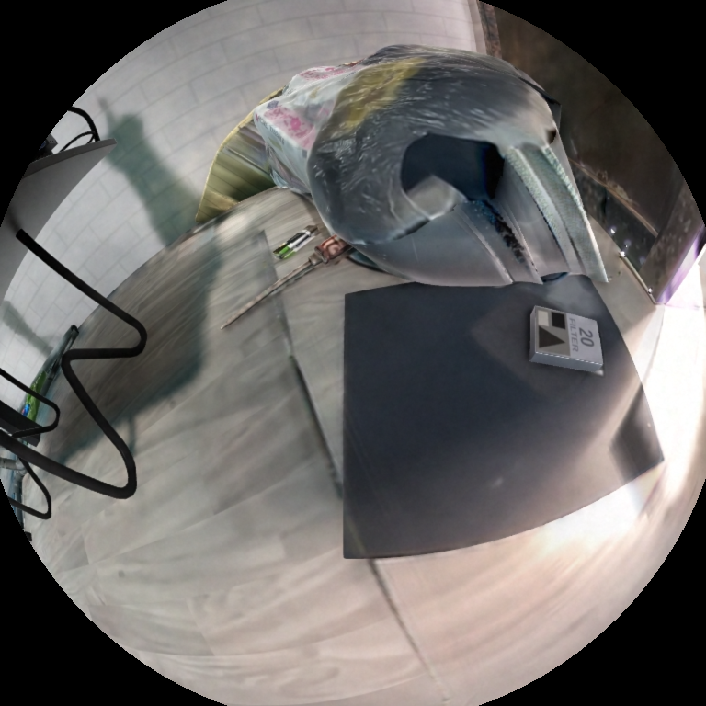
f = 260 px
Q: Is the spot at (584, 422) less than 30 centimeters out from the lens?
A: Yep
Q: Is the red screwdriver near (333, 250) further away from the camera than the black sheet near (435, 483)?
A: Yep
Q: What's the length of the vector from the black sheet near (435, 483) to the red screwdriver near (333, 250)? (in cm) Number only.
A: 25.4
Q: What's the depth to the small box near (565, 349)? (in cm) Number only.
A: 15.7
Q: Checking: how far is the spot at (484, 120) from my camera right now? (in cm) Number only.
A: 11.3
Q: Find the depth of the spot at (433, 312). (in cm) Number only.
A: 22.2
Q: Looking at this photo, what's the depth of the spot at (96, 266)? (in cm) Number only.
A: 45.2
